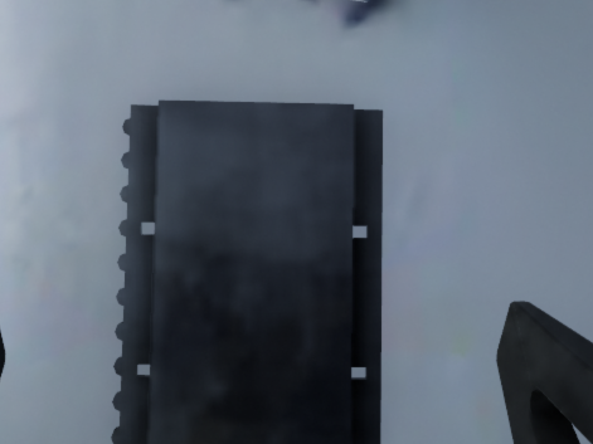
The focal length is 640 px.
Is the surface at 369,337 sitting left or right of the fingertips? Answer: Should be right.
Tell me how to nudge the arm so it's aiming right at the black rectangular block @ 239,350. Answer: Move 0.2 inches left and 1.5 inches down.
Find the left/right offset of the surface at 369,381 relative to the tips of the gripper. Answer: I'd say 1.1 inches right.
